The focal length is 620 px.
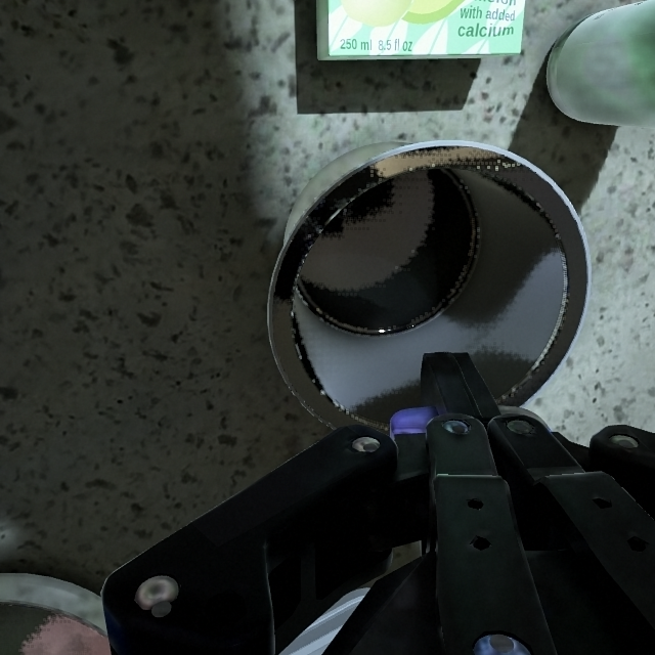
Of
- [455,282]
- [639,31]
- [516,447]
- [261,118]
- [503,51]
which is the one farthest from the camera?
[455,282]

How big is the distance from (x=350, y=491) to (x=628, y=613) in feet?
0.15

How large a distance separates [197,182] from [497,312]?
5.11 inches

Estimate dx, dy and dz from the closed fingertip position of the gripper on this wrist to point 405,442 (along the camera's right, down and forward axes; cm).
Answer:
(-1.5, 0.8, -4.1)

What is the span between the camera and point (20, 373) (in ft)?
0.89

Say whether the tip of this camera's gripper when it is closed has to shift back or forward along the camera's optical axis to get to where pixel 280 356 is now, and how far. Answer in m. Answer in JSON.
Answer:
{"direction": "forward", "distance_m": 0.026}

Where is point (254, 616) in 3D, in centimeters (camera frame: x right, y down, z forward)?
(-0.9, 3.7, 8.0)

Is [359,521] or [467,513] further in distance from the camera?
[359,521]

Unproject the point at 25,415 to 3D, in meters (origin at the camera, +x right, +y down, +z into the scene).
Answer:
(-0.135, 0.039, 0.279)

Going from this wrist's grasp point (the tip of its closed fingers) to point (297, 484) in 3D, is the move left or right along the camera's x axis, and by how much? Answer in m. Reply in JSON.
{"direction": "left", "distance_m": 0.037}

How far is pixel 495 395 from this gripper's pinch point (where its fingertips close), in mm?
51

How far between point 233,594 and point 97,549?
0.845 ft

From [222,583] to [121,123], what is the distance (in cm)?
20.2

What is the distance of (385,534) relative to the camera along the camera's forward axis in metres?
0.12

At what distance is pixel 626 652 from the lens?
77 millimetres

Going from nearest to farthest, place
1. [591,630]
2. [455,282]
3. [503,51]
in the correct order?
[591,630], [503,51], [455,282]

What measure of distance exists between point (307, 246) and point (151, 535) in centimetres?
19.8

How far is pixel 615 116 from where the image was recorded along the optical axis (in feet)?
0.71

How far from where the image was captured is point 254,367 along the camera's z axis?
283 millimetres

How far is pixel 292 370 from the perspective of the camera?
0.648ft

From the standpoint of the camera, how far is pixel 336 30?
0.663 feet

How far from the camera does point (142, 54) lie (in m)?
0.23

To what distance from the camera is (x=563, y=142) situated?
26.2cm

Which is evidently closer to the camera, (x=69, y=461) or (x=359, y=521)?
(x=359, y=521)

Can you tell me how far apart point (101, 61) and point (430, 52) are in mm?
120

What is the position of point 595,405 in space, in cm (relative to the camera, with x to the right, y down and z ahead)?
(13.4, 3.9, 31.3)

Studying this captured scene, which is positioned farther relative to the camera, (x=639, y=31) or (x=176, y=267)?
(x=176, y=267)
